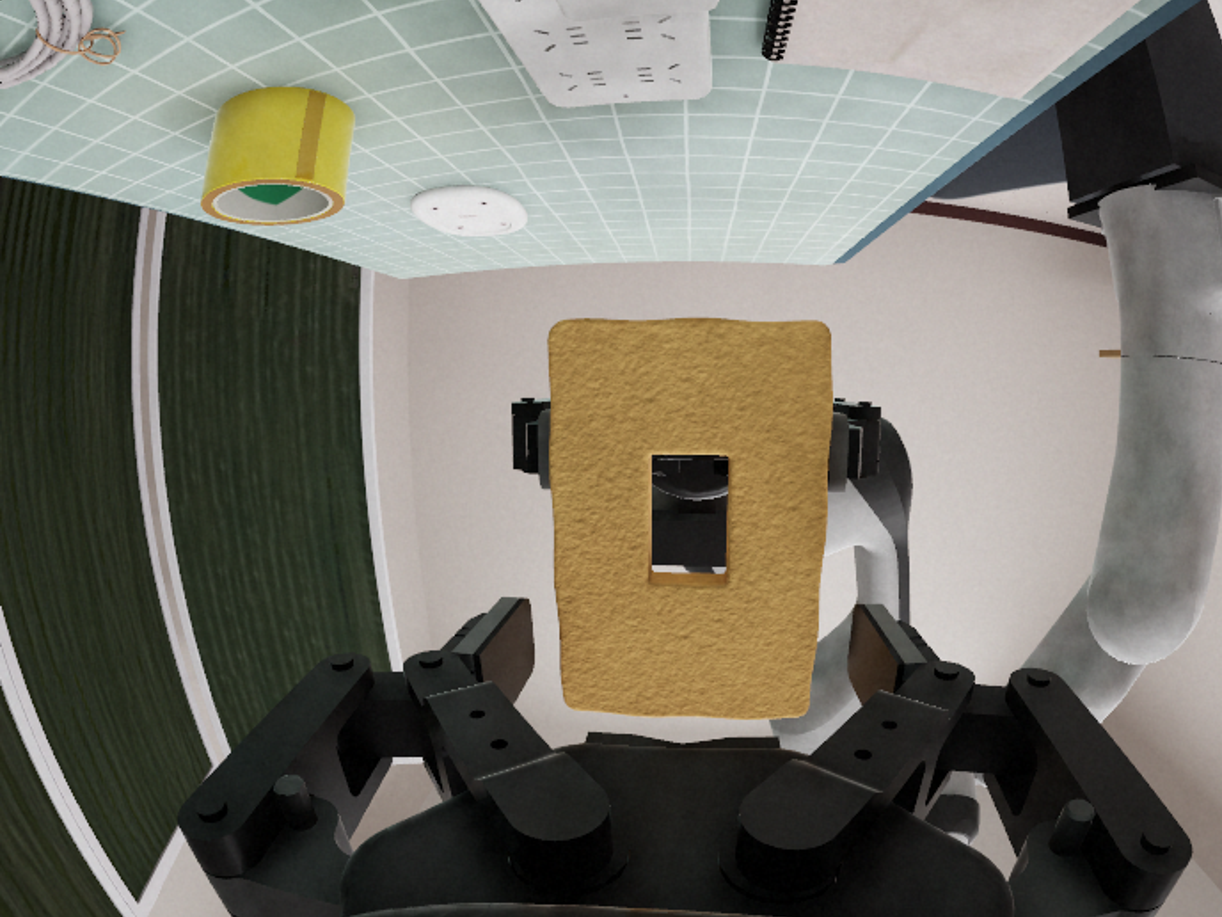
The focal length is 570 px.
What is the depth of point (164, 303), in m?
0.835
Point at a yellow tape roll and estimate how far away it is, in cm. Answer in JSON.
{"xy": [267, 171], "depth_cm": 22.6}
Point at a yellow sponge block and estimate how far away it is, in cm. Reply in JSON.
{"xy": [698, 663], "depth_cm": 15.4}
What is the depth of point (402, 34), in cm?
20.3
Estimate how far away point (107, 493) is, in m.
0.708
